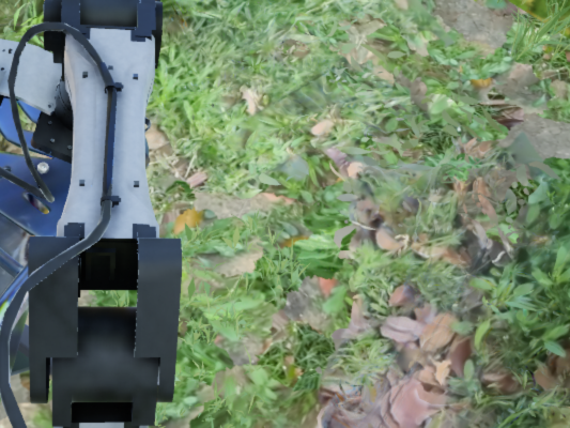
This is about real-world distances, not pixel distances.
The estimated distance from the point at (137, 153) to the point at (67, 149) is 244 mm.
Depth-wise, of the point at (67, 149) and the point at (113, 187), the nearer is the point at (113, 187).
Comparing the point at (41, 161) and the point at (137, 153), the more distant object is the point at (41, 161).
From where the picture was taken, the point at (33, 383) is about 641 mm away.
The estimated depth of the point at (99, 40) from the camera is 720 mm.
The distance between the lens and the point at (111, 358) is 647 mm.
